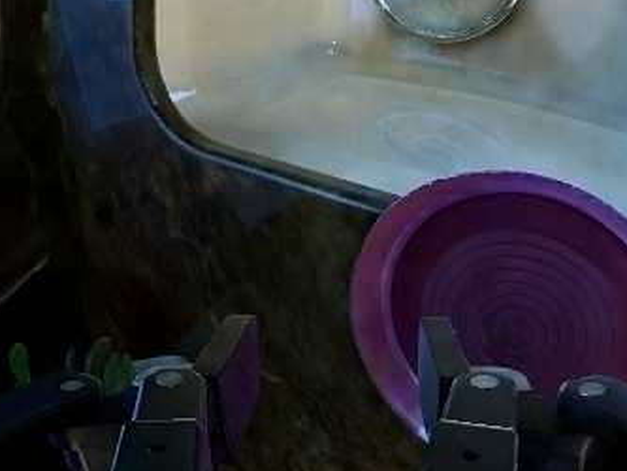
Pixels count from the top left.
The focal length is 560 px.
nearest pick (pixel x=279, y=100, pixel x=595, y=183)	pixel x=595, y=183
distance camera to pixel x=245, y=115 (meters)	0.424
camera-to-pixel x=328, y=204 distance (meters)	0.330
